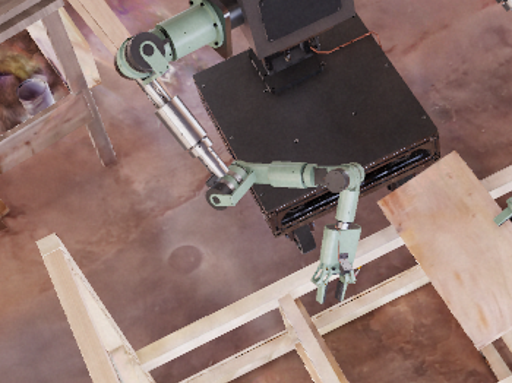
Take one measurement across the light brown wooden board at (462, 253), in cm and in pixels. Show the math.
Real size ≈ 25.0 cm
Edge pixels: (428, 277), (510, 221)
Size in the image = √((510 − 428)² + (277 − 221)²) = 99 px
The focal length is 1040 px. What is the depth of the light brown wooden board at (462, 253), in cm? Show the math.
Depth = focal length × real size / size in the image = 1040 × 25.0 / 99 = 262.6 cm
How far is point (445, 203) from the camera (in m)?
2.73
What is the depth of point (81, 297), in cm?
219.4
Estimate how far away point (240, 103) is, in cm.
305.4
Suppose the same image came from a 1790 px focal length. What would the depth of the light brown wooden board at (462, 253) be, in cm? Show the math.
Depth = focal length × real size / size in the image = 1790 × 25.0 / 99 = 452.0 cm
